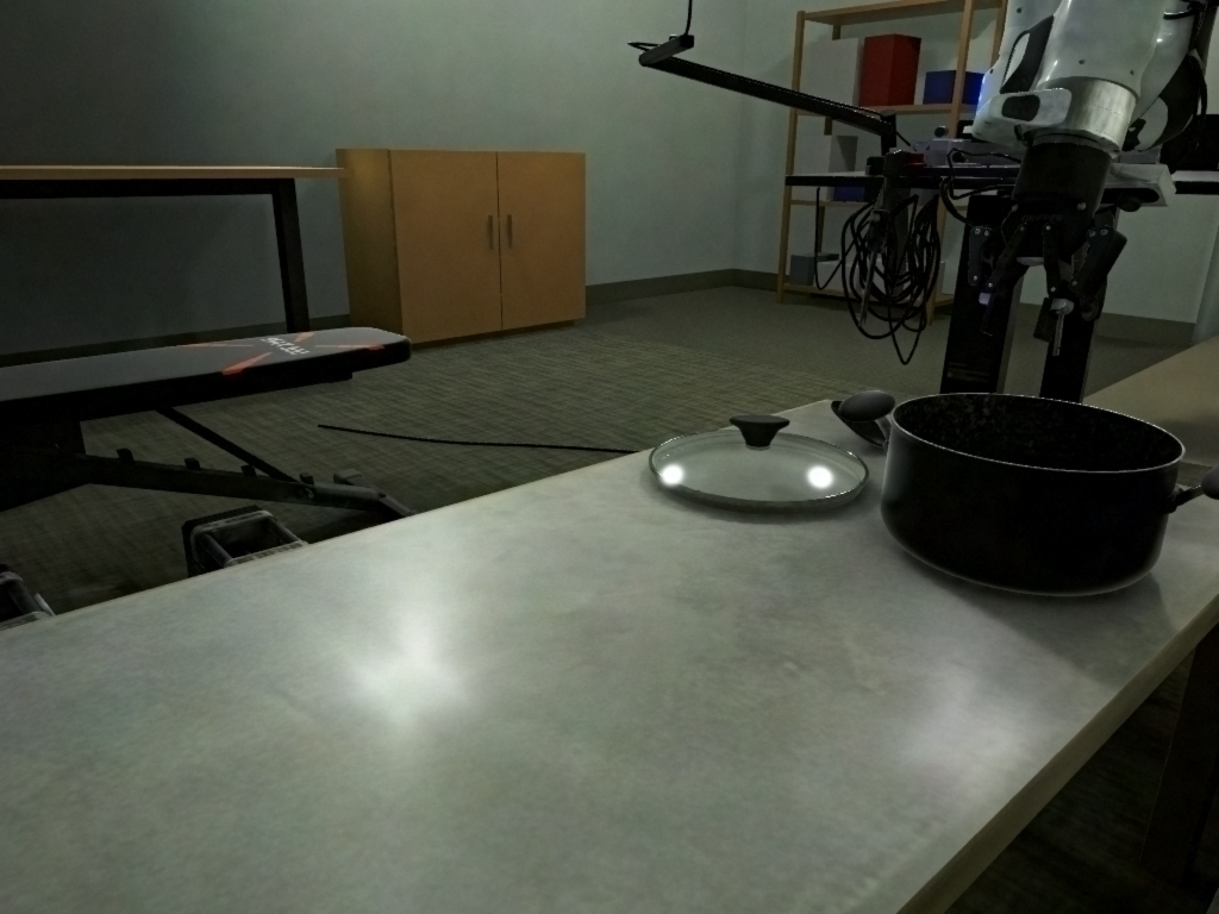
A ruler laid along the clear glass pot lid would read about 232mm.
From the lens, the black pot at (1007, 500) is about 648mm away.
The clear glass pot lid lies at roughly 854mm from the camera.
